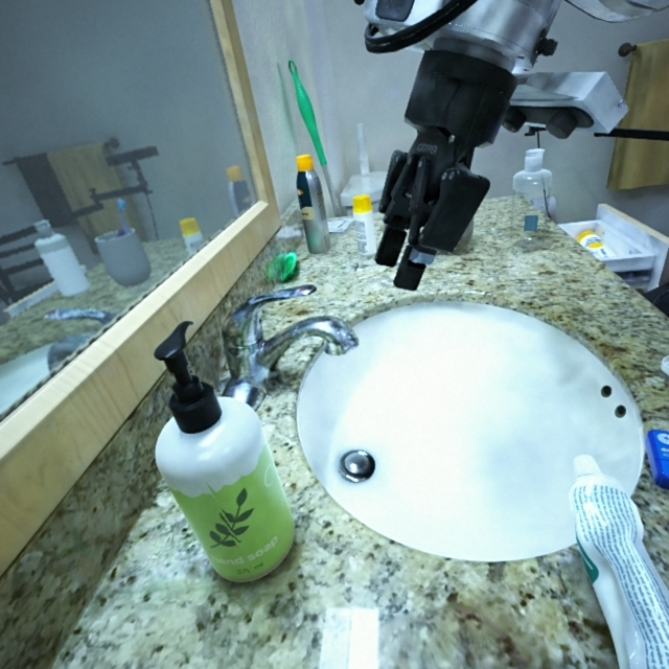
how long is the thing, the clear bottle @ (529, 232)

It's 5.0 inches long.

